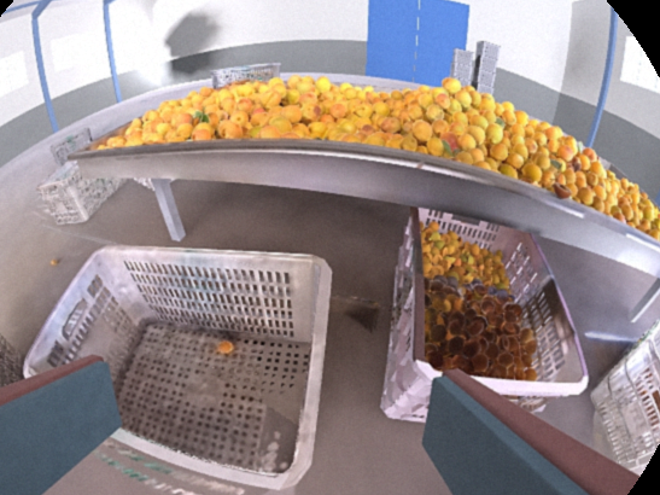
Horizontally speaking, is the point at (436,326) right of the tool tip? Answer yes or no.
Yes
Lateral offset direction of the plastic basket @ (401,386) relative to the TCP: left or right?
Right
Is it a move to the right to line the TCP up with the point at (218,251)? Answer yes or no.
No
